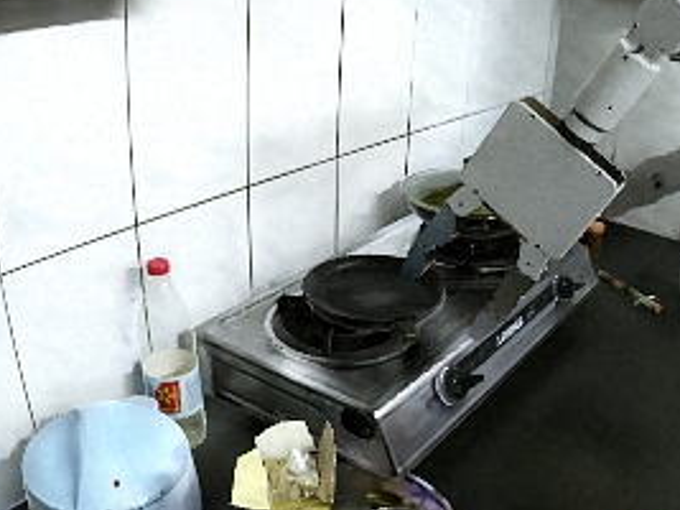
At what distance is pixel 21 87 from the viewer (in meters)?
0.762

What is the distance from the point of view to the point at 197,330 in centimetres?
102.3

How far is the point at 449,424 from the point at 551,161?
14.67 inches

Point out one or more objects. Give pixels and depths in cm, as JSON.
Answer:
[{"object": "clear bottle", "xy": [174, 340], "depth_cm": 92.9}, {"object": "black pan", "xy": [403, 307], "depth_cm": 100.7}]

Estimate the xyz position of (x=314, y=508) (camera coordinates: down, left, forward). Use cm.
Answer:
(25.6, 3.3, 73.8)

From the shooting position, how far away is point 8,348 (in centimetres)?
83.7

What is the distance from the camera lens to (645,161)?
66.08 inches

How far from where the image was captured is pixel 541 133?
0.786 metres

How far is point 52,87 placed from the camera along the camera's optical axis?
31.18 inches

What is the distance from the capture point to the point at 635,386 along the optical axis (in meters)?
1.129

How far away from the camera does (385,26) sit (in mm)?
1217

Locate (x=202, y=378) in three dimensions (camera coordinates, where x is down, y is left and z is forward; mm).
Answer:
(170, 195, 1032)
